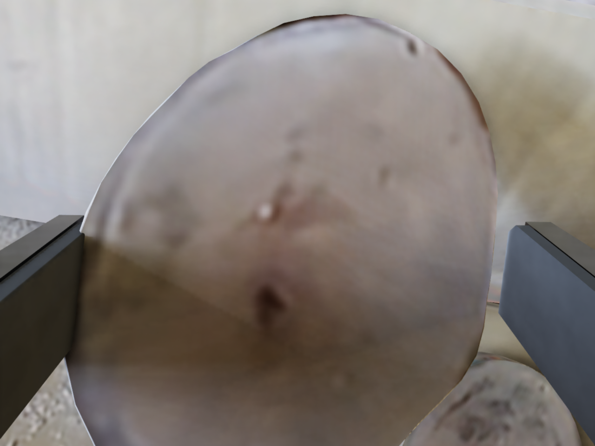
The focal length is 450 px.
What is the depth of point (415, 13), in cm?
10.7
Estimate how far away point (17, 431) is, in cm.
15.0
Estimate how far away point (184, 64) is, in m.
0.120
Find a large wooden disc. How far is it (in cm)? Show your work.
Position in the image: (300, 306)
Edge pixels: (79, 229), (495, 229)
Size in pixels = 495 - 79 = 416 px
Real size ≈ 7.0 cm
Distance from the camera = focal length · real size / size in pixels = 450 · 7.0 / 416 = 7.6 cm
